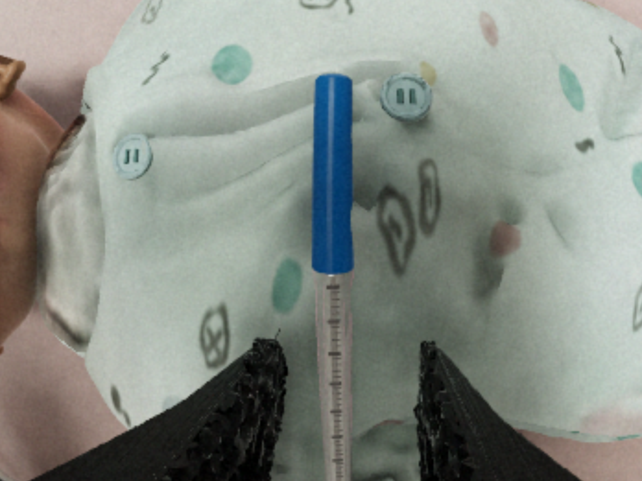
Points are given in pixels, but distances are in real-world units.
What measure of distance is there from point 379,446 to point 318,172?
0.100 metres

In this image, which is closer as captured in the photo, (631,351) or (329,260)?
(329,260)

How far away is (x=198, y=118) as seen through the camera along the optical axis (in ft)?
0.313

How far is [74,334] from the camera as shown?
0.406 feet

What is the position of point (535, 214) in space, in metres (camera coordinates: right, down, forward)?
(0.055, -0.007, 0.099)

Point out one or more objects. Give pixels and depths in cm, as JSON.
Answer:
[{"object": "stick thermometer", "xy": [340, 257], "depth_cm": 8.7}]

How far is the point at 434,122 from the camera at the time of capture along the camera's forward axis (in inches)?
3.42

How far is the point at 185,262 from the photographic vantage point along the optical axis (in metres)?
0.101

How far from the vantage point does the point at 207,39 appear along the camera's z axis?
0.329ft

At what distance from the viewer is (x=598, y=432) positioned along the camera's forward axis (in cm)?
12.3

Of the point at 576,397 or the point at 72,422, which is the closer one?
the point at 576,397

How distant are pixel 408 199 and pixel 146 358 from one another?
0.287 feet

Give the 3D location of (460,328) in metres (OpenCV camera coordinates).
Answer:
(0.034, 0.022, 0.100)

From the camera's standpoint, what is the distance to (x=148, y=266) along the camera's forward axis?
0.103m

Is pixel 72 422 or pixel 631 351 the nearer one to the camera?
pixel 631 351

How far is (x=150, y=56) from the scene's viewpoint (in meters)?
0.106

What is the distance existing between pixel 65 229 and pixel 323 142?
0.269 ft

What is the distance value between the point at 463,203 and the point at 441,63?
0.035m
